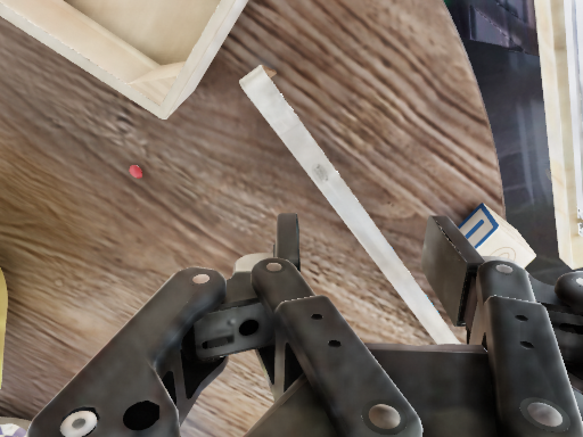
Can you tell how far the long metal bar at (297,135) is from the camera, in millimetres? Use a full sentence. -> The camera is separated from the long metal bar at (297,135) by 223mm.
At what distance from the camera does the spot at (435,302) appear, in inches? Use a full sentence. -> The spot at (435,302) is at a depth of 12.2in.
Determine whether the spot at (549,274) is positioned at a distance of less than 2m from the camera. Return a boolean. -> true
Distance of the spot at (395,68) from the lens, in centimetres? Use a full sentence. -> In this image, the depth of the spot at (395,68) is roughly 24.9cm.
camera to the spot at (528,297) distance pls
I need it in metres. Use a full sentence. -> The depth of the spot at (528,297) is 0.113m.
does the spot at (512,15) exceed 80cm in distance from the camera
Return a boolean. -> false
